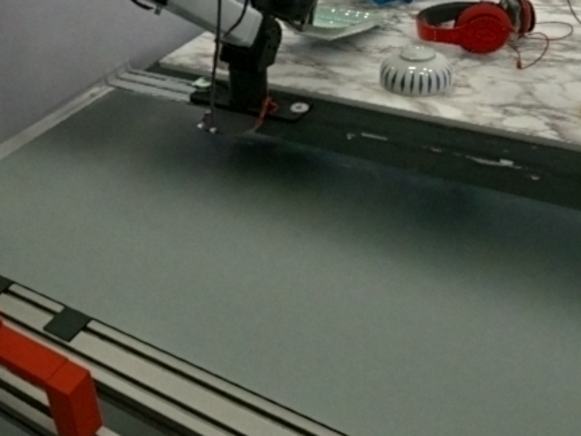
What's the 3D distance the white bowl at <420, 78> to the light green divided plate at <351, 20>?
11.1 in.
Give me the range from the camera to the light green divided plate at <351, 20>.
51.8 in.
What's the camera's distance to the white bowl at <420, 78>?
43.1 in.
